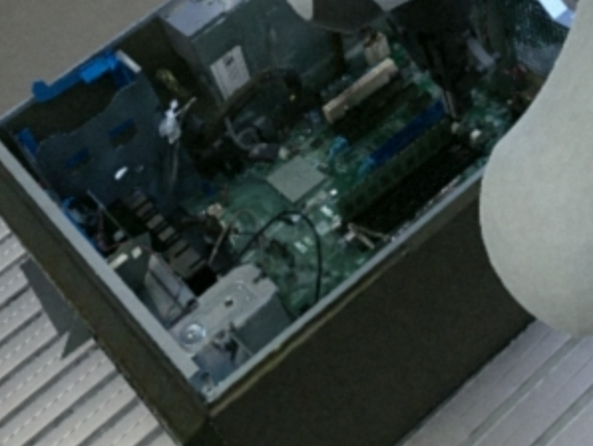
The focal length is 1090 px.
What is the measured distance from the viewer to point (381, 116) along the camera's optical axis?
1037mm

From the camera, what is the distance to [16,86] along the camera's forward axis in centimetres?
244.8

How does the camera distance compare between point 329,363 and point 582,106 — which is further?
point 329,363

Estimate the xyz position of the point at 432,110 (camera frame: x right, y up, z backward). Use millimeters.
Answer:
(128, 106, -1016)

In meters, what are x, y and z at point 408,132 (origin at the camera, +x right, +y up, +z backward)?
(0.105, 0.084, -1.008)

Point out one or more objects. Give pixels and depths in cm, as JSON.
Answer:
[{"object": "ram stick", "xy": [355, 196], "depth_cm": 95.3}]

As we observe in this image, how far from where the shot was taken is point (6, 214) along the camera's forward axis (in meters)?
0.884

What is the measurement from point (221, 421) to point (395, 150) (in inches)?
15.18

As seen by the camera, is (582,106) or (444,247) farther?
(444,247)

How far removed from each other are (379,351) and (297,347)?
0.081 m

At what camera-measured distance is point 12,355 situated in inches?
40.29

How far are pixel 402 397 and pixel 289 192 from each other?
0.261 meters

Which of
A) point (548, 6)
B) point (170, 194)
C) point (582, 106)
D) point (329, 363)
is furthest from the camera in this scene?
point (170, 194)

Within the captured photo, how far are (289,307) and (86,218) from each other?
188 mm

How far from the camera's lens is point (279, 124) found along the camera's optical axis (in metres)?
1.062

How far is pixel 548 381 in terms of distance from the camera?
0.843 metres

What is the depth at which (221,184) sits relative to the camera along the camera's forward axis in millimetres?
1036

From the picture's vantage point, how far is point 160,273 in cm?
88.7
